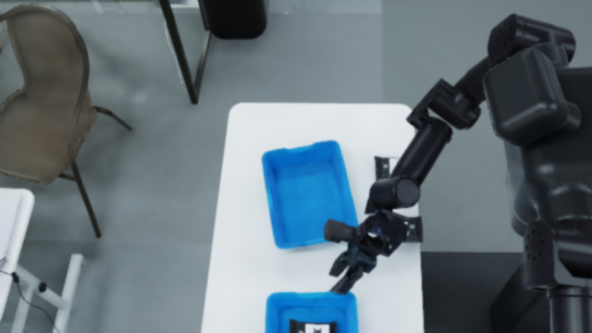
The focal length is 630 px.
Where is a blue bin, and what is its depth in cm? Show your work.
Pixel: (296, 174)
Edges: (268, 201), (349, 187)
Size in the image = √((349 − 268)² + (201 − 187)²) = 82 px
Physical size ≈ 23.9 cm
Depth = focal length × physical size ÷ size in the image = 630 × 23.9 ÷ 82 = 183.6 cm
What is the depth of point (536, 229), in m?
1.053
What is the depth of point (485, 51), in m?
3.080
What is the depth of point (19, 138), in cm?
250.1
